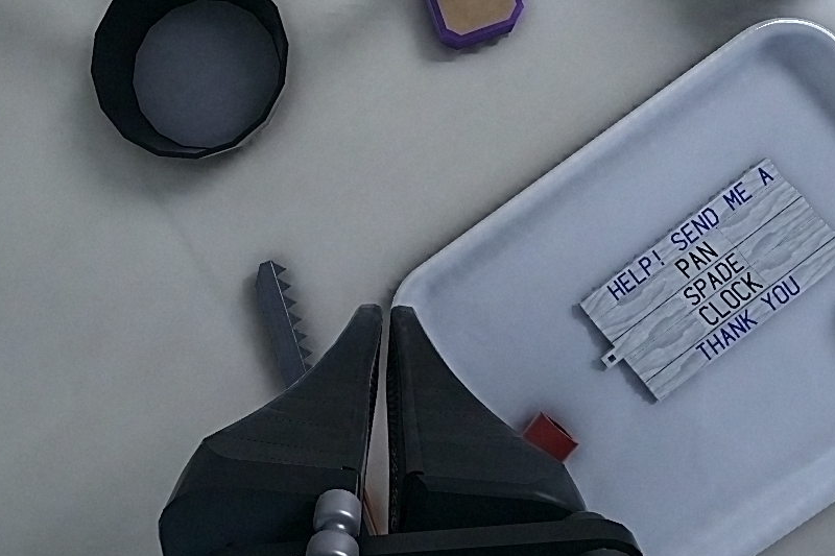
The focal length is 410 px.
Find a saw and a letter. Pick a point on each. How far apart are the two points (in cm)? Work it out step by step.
Saw: pixel (285, 336), depth ~ 21.3 cm
Letter: pixel (658, 304), depth ~ 20.3 cm
Gap in the image plane ~ 18.6 cm
Depth gap = 21.3 - 20.3 = 1.0 cm
Total distance = sqrt(gap in the image plane**2 + depth gap**2) = sqrt(18.6**2 + 1.0**2) = 18.6 cm
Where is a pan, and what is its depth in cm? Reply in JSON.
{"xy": [182, 46], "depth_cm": 23.0}
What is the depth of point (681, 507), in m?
0.202
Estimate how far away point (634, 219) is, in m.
0.210
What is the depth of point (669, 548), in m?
0.201
